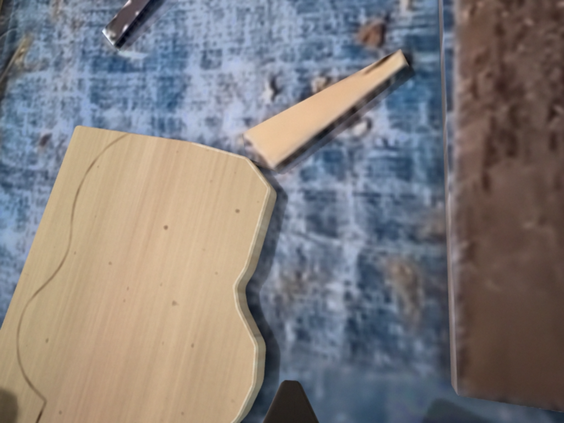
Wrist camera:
closer to camera: the pale wood chip at 275,140 or the chisel at 117,30?
pale wood chip
From the camera, how far is the point at 201,350, in cm? No need to be exact. Digits only.
17
For the point at 115,230 and the point at 516,5, whose distance to the camera is larger?
point at 115,230
The pale wood chip at 275,140 is how far from the chisel at 117,30, in cm? No need to be exact. Digits only.
14
Is the point at 495,102 nearer than 7 cm to the camera or not? Return a boolean.
False
Give me the direct distance from the point at 115,230 to the point at 495,102. [cm] No need to be exact. Digits only.
18
The point at 529,394 — depth, in cm? No need to be exact. Digits only.
12
Report the depth value at the point at 512,362. [cm] No need to be exact. Digits only.
13
